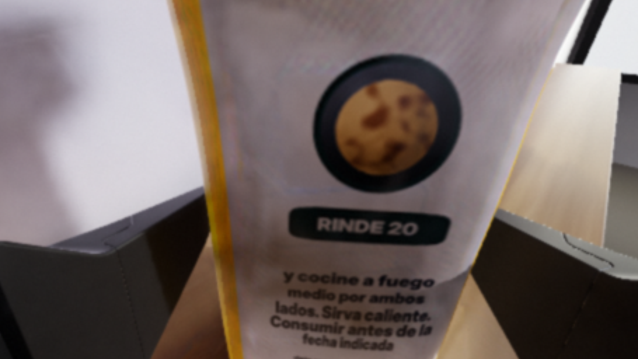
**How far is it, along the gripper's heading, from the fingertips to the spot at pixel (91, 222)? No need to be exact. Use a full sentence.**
Counting only the direction the gripper points, the spot at pixel (91, 222) is ahead of the jaw tips by 9 centimetres.

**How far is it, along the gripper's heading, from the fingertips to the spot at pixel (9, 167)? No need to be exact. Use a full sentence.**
Counting only the direction the gripper points, the spot at pixel (9, 167) is ahead of the jaw tips by 6 centimetres.

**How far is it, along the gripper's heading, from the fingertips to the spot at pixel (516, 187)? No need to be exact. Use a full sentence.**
Counting only the direction the gripper points, the spot at pixel (516, 187) is ahead of the jaw tips by 18 centimetres.

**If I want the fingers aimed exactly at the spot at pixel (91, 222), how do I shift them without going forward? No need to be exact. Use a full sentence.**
The horizontal and vertical correction to target the spot at pixel (91, 222) is 18 centimetres left and 7 centimetres down.

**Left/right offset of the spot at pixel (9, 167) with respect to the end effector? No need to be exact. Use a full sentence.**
The side-to-side move that centers the gripper on the spot at pixel (9, 167) is 20 centimetres left.

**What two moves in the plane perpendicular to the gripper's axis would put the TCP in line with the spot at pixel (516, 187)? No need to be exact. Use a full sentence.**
Aligning the claw with the spot at pixel (516, 187) in the end effector's frame takes 20 centimetres right and 8 centimetres down.

